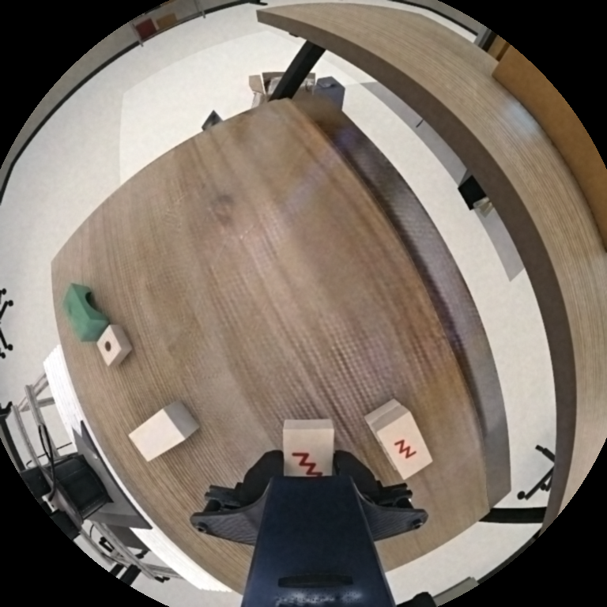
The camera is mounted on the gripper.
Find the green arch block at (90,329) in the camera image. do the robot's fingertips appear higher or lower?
In the camera image, the robot's fingertips appear lower than the green arch block at (90,329).
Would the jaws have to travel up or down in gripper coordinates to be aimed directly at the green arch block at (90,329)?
It's up in the gripper's frame.
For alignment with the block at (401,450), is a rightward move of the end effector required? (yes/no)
Yes
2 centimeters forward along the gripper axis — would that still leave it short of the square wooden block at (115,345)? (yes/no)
Yes
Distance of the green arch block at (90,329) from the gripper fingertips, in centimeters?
approx 22.9 centimeters
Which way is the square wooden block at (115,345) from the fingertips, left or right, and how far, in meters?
0.177 meters left, more or less.
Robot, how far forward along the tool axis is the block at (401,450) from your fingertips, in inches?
Still 0.6 inches.
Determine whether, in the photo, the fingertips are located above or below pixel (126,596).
The fingertips appear above pixel (126,596) in the photo.
